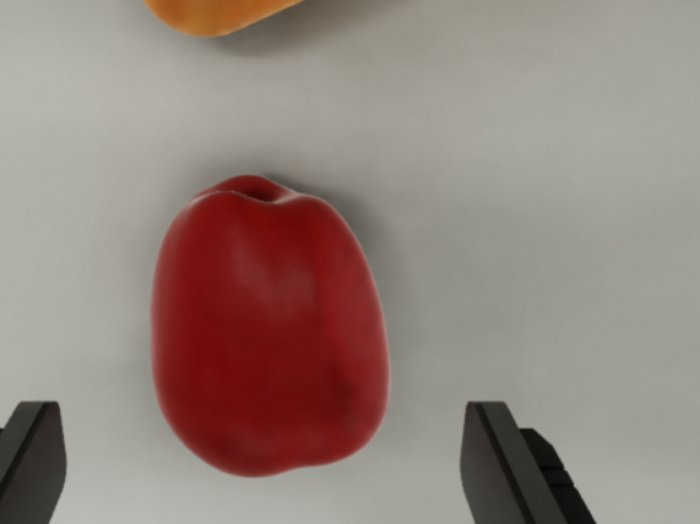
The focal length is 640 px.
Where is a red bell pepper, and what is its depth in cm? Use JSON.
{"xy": [273, 298], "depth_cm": 13.8}
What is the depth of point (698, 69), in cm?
18.0
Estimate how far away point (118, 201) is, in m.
0.190
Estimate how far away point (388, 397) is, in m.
0.155
